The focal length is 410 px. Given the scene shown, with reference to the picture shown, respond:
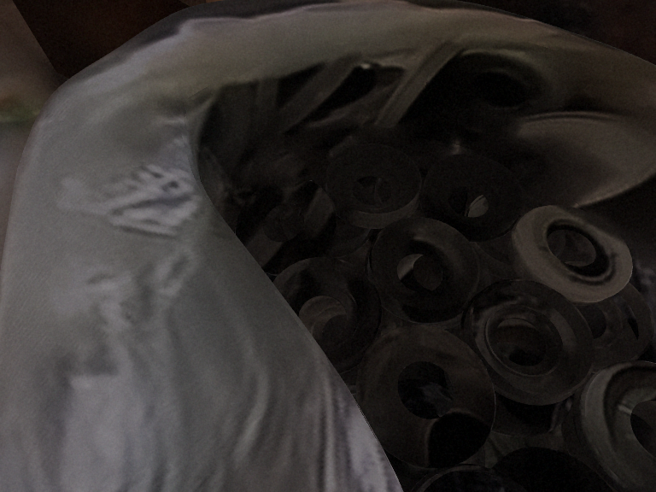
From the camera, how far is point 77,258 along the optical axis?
0.951 feet

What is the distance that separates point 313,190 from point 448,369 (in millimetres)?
259

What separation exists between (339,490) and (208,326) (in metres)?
0.115

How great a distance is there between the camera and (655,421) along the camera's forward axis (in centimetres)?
41.2

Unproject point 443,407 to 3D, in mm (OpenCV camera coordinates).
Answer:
(121, 168, 424)

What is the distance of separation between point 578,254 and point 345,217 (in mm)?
304

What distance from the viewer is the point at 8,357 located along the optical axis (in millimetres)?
280

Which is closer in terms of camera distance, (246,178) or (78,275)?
(78,275)

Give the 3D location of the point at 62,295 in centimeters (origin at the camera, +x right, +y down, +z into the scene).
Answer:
(-18.2, 3.4, 27.9)

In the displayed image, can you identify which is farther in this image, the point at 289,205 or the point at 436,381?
the point at 289,205

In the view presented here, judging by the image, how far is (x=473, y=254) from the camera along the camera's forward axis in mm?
468

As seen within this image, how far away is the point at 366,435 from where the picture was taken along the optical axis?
8.89 inches

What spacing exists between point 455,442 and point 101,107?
0.438 meters

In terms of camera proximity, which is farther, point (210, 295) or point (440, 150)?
point (440, 150)

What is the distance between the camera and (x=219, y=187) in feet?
1.706

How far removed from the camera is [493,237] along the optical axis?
50.2cm

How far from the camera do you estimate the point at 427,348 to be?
0.405 meters

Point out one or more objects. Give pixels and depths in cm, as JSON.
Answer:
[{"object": "thick dark ring", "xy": [478, 397], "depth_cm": 38.0}]
